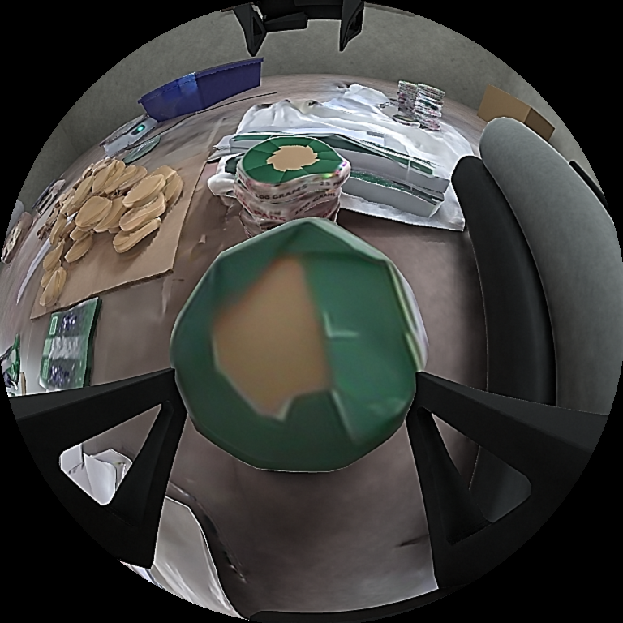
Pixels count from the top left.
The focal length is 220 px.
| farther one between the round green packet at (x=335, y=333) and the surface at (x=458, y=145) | surface at (x=458, y=145) |
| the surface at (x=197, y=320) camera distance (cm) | 7.2 |
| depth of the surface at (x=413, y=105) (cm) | 51.8 |
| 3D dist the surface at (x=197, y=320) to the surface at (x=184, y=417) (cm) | 3.8 |
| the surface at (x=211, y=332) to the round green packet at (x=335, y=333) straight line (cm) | 4.3 |
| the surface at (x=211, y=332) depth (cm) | 7.1 |
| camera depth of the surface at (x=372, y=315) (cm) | 7.4 |
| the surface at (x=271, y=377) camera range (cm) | 6.6 |
